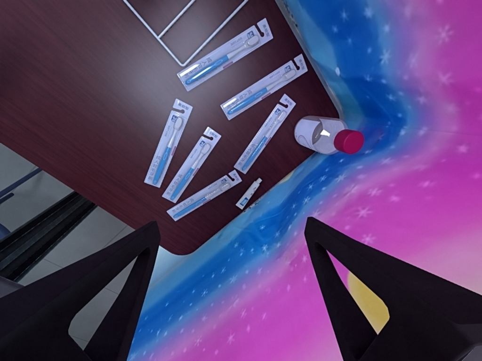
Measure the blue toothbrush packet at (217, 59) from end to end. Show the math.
Real size ≈ 22.4 cm
Endpoints: (182, 82), (269, 27)
Size in pixels = √((269 − 182)² + (82 − 27)²) = 103 px
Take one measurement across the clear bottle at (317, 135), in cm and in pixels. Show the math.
Real size ≈ 7.5 cm
Endpoints: (312, 149), (326, 117)
Size in pixels = √((326 − 312)² + (149 − 117)²) = 35 px
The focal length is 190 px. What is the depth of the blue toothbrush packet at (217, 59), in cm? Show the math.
Distance = focal length × real size ÷ size in pixels = 190 × 22.4 ÷ 103 = 41.3 cm
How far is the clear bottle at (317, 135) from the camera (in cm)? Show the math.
Distance = focal length × real size ÷ size in pixels = 190 × 7.5 ÷ 35 = 40.7 cm
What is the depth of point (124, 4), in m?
0.360
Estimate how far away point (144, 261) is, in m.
0.099
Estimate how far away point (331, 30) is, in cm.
34.4
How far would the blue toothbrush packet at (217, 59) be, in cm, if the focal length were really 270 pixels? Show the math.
Distance = focal length × real size ÷ size in pixels = 270 × 22.4 ÷ 103 = 58.7 cm
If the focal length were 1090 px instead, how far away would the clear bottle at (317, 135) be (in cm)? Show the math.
Distance = focal length × real size ÷ size in pixels = 1090 × 7.5 ÷ 35 = 233.6 cm
